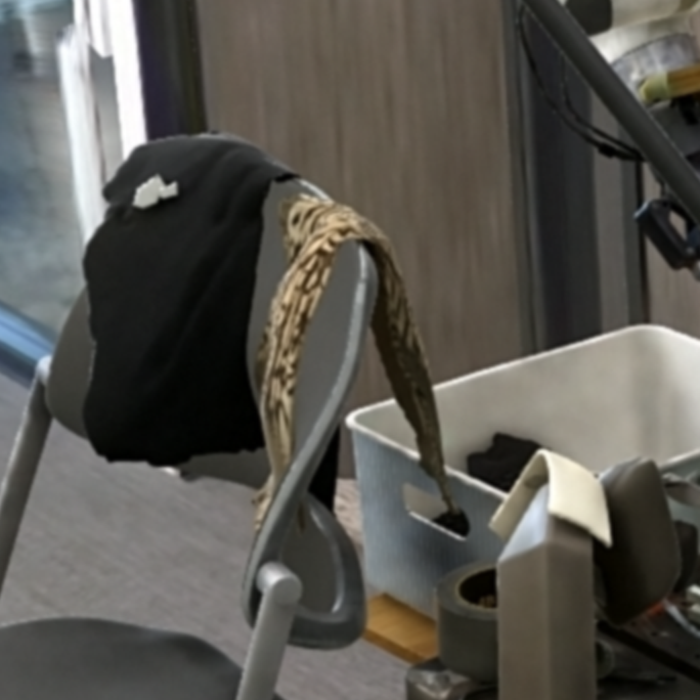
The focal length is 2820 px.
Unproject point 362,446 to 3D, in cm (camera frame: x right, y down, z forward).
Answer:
(1.2, 8.8, 258.8)

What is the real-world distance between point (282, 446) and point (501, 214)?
2.244 m

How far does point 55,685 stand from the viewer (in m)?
2.365

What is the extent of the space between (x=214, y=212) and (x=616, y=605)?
47.8 centimetres

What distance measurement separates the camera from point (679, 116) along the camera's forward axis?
2.334 metres

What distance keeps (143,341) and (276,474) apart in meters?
0.167

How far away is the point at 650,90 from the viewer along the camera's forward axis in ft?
7.488

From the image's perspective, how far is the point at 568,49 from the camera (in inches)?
65.07

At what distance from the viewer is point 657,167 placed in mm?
1628

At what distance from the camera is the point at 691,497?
2.082 meters

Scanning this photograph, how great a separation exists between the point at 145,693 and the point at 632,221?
1170 millimetres

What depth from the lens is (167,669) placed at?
2384 mm

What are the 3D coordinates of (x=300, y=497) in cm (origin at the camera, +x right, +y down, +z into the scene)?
(-3.5, 10.5, 201.4)

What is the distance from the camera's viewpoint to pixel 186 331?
2219mm
